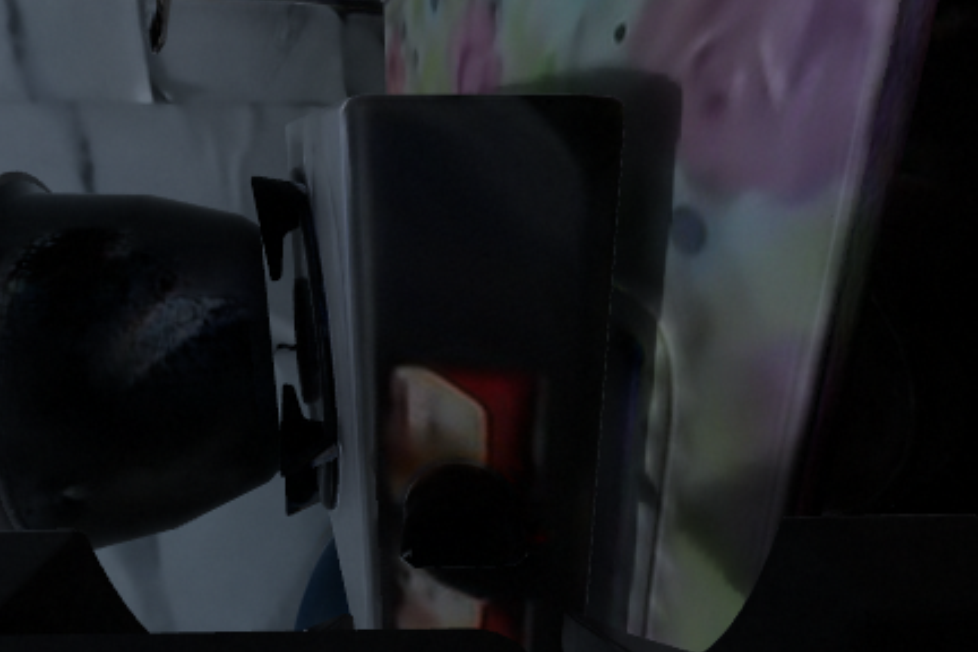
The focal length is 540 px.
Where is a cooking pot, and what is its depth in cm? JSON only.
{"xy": [89, 417], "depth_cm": 23.5}
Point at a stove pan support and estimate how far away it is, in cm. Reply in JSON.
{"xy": [311, 485], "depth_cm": 37.2}
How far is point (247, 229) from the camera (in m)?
0.31
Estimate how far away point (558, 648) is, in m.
0.20
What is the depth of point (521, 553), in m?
0.17
